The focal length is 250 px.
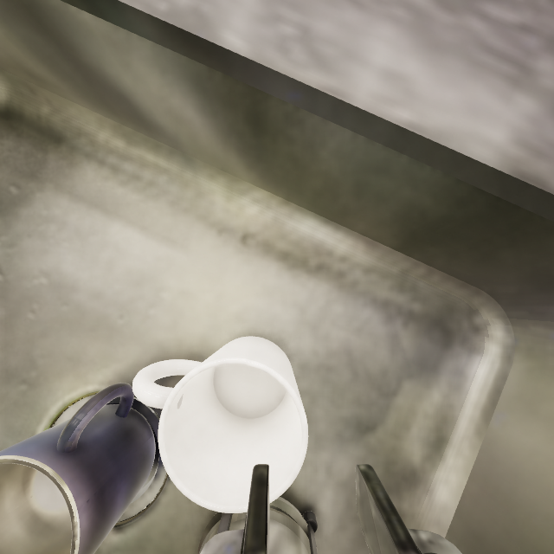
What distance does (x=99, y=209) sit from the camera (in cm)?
23.0

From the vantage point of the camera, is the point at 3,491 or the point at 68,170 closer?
the point at 3,491

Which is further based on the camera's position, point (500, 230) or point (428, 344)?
point (428, 344)

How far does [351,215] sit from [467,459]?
0.21 metres

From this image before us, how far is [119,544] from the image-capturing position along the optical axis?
0.21 metres

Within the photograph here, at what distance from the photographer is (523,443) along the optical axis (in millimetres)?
164

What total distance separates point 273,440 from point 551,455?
0.17 meters

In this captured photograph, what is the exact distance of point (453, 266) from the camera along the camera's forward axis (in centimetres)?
18.0

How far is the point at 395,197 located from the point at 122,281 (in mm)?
231

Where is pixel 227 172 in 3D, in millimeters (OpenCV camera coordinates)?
(-40, -85, 201)

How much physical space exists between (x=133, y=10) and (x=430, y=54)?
0.364ft

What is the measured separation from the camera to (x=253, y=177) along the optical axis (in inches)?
7.44

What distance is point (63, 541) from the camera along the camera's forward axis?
180 millimetres

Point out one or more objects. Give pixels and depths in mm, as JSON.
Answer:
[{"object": "white mug", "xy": [198, 422], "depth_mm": 172}]

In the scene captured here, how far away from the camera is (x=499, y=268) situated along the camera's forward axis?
0.15 meters

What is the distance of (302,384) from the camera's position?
0.22 meters

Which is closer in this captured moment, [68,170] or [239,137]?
[239,137]

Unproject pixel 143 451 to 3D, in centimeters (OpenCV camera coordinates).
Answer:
(-11.1, 14.4, 20.5)
